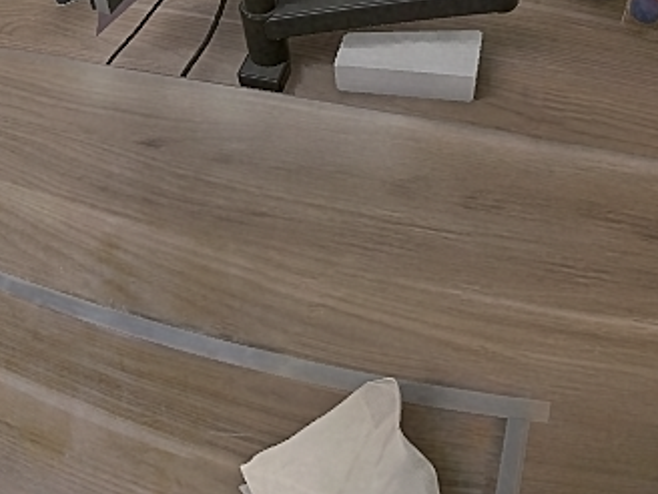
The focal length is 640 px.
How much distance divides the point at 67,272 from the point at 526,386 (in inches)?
15.57

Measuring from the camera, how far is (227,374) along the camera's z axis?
48.5cm

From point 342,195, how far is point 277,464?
0.779ft

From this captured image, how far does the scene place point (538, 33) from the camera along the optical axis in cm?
67.0

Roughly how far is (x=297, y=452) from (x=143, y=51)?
1.669 feet

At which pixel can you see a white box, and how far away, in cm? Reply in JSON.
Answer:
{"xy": [396, 73], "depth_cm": 61.5}

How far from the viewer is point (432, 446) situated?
17.46 inches

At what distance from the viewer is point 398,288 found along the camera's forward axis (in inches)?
19.85

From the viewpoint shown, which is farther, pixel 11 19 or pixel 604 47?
pixel 11 19

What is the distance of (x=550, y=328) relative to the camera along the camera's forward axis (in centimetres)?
47.3

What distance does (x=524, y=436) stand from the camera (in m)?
0.437

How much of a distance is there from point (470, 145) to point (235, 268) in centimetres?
23.5

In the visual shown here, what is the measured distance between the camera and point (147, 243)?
54.6cm

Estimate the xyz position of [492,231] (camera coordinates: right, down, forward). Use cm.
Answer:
(13.6, -1.1, 51.8)

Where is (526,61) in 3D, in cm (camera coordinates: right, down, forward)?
(21.5, -20.3, 65.1)

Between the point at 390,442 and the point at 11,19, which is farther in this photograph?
the point at 11,19

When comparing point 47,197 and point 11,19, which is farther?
point 11,19

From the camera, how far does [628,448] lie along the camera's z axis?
1.380 ft
